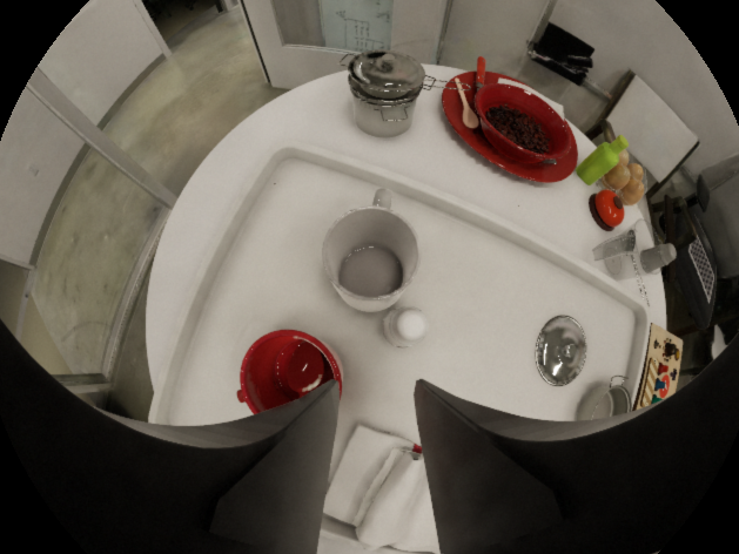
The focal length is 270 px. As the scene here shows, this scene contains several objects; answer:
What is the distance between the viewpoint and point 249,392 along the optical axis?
21.1 cm

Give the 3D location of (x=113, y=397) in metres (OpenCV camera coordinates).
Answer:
(-1.416, 0.660, 0.928)

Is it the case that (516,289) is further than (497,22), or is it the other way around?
(497,22)

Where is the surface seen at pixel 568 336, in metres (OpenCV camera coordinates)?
(0.256, 0.076, 0.282)

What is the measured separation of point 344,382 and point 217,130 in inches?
63.72

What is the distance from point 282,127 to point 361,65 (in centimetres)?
16.5

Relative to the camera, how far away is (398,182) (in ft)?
1.034

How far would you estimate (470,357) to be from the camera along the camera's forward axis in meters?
0.290

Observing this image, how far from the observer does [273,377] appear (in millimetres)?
274

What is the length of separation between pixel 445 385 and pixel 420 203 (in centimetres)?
22.1

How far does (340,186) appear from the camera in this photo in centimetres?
33.9

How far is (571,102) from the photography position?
2.601ft

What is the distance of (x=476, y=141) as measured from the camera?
1.120 feet

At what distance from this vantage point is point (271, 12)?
2.560 feet

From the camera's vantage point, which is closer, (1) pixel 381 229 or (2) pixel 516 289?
(1) pixel 381 229

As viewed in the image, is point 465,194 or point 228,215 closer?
point 228,215

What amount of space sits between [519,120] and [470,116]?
8.7 centimetres
